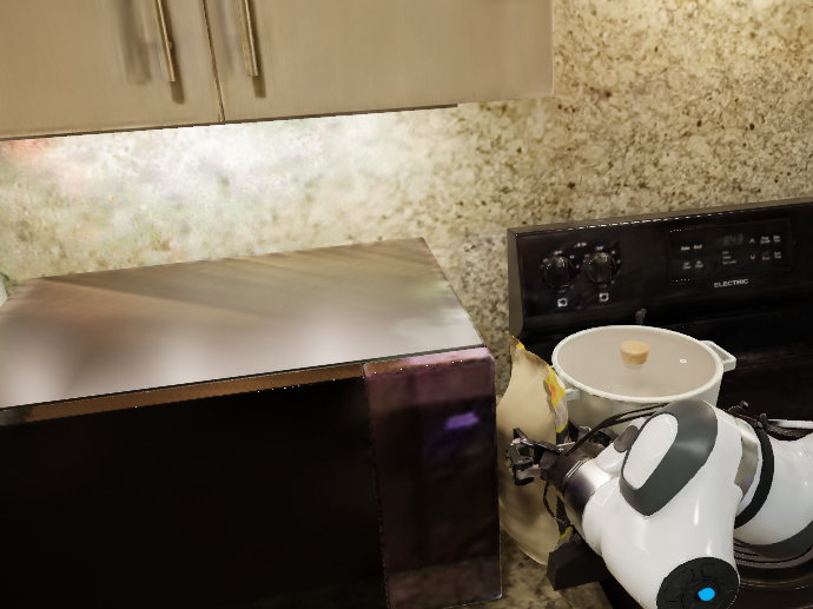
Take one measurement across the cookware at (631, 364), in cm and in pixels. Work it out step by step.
Real size ≈ 24.6 cm
Endpoints: (552, 364), (720, 364)
Apparent size = 720 - 552 = 168 px
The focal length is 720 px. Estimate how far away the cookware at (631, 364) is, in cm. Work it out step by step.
Depth = focal length · real size / apparent size = 720 · 24.6 / 168 = 105.4 cm
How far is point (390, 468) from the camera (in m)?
0.793
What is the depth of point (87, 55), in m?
0.787
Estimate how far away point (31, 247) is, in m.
1.133
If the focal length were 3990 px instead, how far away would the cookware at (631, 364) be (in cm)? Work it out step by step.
Depth = focal length · real size / apparent size = 3990 · 24.6 / 168 = 584.2 cm
